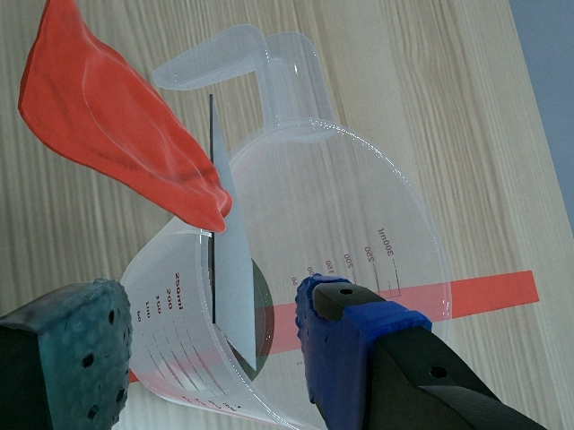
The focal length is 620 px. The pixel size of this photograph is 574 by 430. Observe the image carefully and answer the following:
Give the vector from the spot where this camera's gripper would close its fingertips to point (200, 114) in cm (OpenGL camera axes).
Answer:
(-2.4, 5.7, -15.1)

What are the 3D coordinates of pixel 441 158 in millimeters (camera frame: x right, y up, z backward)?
(92, 34, -370)

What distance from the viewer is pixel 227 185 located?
0.146 m

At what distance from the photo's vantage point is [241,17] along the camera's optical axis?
0.993 feet

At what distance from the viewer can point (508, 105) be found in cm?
43.2

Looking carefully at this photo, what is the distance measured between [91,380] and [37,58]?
0.184ft

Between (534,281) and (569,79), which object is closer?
(534,281)

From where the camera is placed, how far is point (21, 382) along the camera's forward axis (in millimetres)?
84

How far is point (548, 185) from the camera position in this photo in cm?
43.6

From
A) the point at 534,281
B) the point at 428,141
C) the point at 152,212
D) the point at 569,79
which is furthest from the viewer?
the point at 569,79

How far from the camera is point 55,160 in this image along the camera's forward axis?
228mm

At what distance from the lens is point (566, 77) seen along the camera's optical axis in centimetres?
96.7

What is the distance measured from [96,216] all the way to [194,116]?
65 mm

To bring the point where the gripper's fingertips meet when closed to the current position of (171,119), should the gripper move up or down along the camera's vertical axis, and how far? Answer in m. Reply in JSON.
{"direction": "up", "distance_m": 0.027}

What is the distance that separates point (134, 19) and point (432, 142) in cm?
18.7

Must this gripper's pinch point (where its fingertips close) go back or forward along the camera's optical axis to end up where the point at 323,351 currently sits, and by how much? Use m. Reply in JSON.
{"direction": "back", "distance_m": 0.020}

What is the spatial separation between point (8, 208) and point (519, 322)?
292 mm

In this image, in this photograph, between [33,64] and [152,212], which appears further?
[152,212]

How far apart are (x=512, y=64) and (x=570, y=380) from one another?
22.0 centimetres

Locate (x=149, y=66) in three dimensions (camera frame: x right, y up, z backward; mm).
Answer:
(-58, 63, -263)

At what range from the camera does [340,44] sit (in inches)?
13.44

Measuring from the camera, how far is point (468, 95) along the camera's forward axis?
40.5 cm

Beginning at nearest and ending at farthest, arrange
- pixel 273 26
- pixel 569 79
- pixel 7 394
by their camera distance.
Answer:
pixel 7 394, pixel 273 26, pixel 569 79

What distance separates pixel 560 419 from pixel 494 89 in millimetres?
216

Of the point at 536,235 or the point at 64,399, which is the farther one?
the point at 536,235

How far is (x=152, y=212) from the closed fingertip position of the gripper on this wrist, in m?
0.131

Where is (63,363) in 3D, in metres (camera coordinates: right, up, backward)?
(-0.033, -0.022, -0.091)
